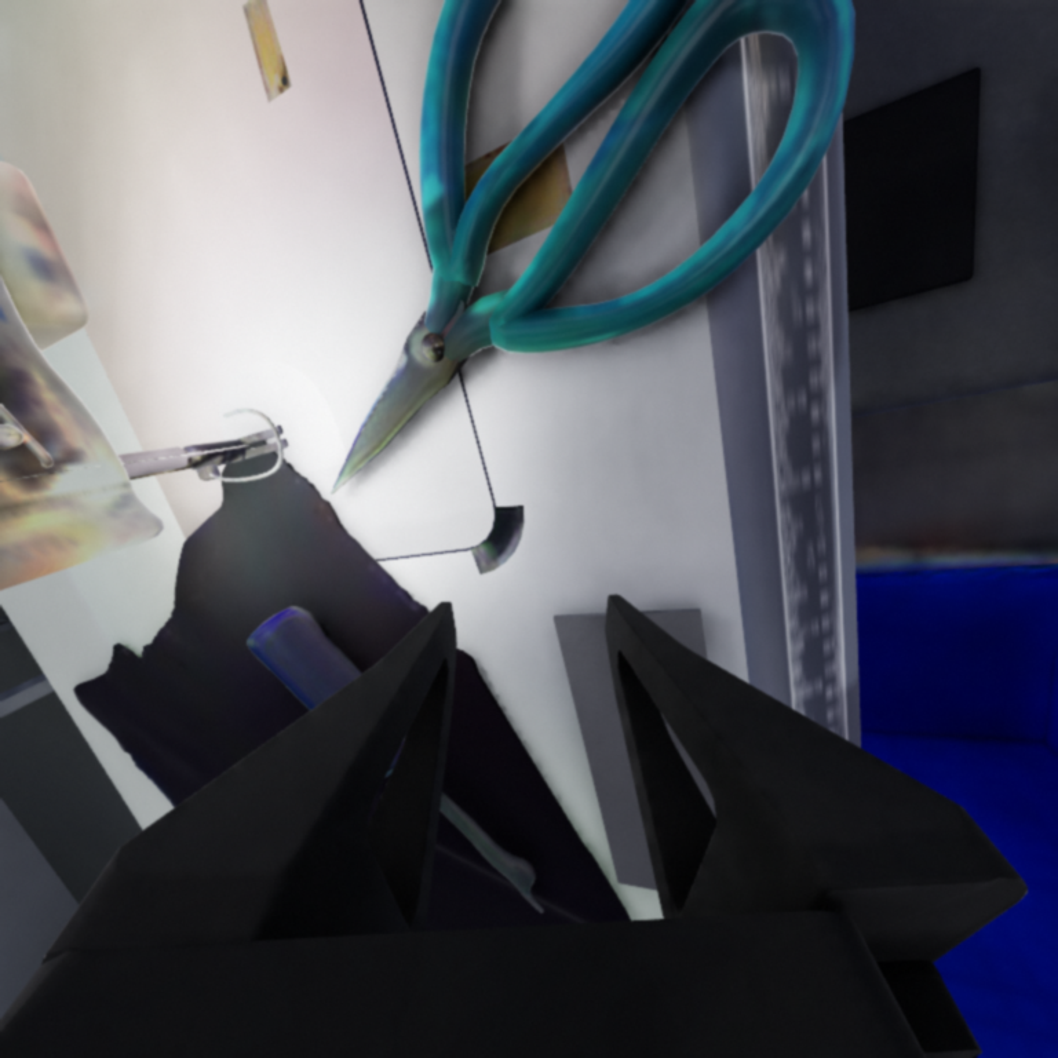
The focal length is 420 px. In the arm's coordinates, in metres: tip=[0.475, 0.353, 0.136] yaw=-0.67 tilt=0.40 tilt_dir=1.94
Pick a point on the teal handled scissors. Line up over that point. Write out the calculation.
Teal handled scissors: at (732, 245)
Where the gripper would land: (566, 557)
Gap right in the picture ≈ 0.044 m
Gap up in the picture ≈ 0.090 m
Picture right, in the arm's axes = (cos(yaw), sin(yaw)) = (cos(-0.67), sin(-0.67)) = (0.784, -0.621)
Picture up, in the arm's axes = (-sin(yaw), cos(yaw)) = (0.621, 0.784)
Move = gap right × picture right + gap up × picture up = 0.044 × (0.784, -0.621) + 0.090 × (0.621, 0.784) = (0.090, 0.043) m
Goal = tip + move = (0.475, 0.353) + (0.090, 0.043) = (0.565, 0.396) m
Length of the move = √(0.090² + 0.043²) = 0.100 m
Lined up already (within 0.02 m)? 0.100 ≥ 0.02, so no
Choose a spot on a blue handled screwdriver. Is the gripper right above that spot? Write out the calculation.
Blue handled screwdriver: at (320, 672)
Where the gripper would land: (566, 557)
Gap right in the picture ≈ -0.100 m
Gap up in the picture ≈ -0.052 m
Picture right, in the arm's axes = (cos(yaw), sin(yaw)) = (cos(-0.67), sin(-0.67)) = (0.784, -0.621)
Picture up, in the arm's axes = (-sin(yaw), cos(yaw)) = (0.621, 0.784)
Move = gap right × picture right + gap up × picture up = -0.100 × (0.784, -0.621) + (-0.052) × (0.621, 0.784) = (-0.111, 0.021) m
Goal = tip + move = (0.475, 0.353) + (-0.111, 0.021) = (0.364, 0.374) m
Length of the move = √((-0.111)² + 0.021²) = 0.113 m
Lined up (within 0.02 m)? 0.113 ≥ 0.02, so no
